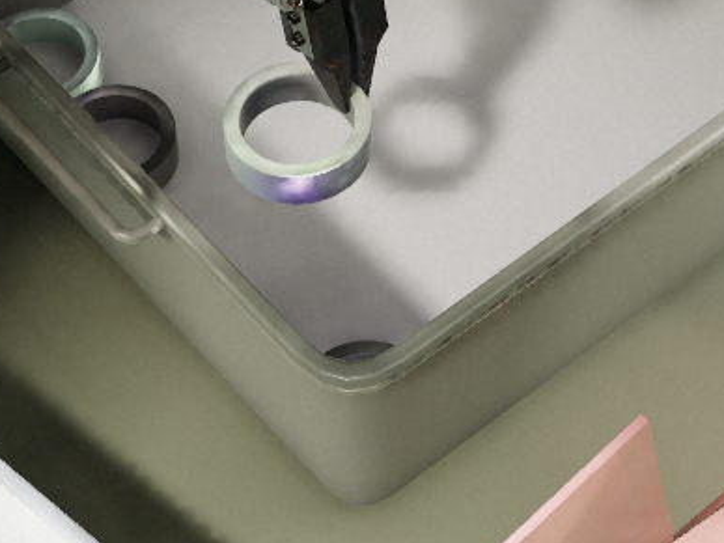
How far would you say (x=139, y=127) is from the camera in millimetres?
942

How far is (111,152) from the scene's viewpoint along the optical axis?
0.799m

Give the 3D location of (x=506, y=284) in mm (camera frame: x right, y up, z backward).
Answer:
(49, -4, -762)

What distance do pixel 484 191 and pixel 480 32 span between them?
0.278ft

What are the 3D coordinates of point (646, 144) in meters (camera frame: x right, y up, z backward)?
(0.116, 0.052, -0.930)

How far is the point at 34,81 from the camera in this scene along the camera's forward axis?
820 mm

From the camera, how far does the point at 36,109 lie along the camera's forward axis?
86.3cm

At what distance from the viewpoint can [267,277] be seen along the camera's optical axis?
89.6cm

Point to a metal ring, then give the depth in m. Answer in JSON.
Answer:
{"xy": [295, 191], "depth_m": 0.785}

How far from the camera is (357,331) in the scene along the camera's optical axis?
881mm

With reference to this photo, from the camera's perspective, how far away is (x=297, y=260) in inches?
35.47

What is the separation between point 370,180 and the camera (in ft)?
3.028
